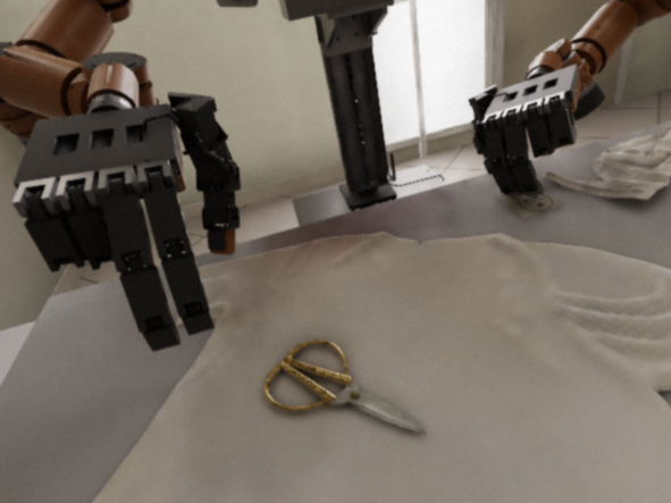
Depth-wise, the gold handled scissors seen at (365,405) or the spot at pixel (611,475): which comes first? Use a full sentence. Of the gold handled scissors seen at (365,405) and the spot at pixel (611,475), the shallower in depth is the spot at pixel (611,475).
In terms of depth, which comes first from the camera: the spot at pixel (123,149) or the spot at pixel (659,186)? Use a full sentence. For the spot at pixel (123,149) versus the spot at pixel (659,186), closer to the camera is the spot at pixel (123,149).
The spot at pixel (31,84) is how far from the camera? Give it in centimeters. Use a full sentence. The z-distance from the camera to the spot at pixel (31,84) is 59.7cm.
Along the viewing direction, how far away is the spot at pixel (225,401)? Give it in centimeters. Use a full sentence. The distance from the camera to the spot at pixel (225,401) is 47.8cm.
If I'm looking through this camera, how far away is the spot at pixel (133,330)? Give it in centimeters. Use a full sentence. Seen from the camera, the spot at pixel (133,330) lies at a depth of 62.3cm.
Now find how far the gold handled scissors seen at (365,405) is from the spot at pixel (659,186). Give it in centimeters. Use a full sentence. Measured point to point, the spot at pixel (659,186) and the gold handled scissors seen at (365,405) are 55.4cm apart.
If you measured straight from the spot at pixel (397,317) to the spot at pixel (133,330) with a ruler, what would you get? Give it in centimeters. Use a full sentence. distance from the spot at pixel (397,317) to the spot at pixel (133,330) is roughly 38.0cm
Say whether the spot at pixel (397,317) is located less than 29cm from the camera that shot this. No.
